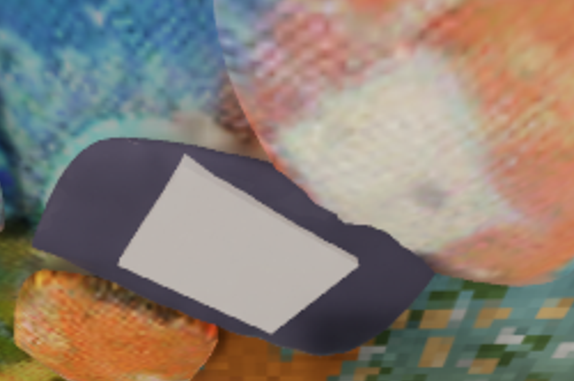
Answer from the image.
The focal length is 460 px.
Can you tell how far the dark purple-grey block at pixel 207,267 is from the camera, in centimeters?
6
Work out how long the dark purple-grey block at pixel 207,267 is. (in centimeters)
5
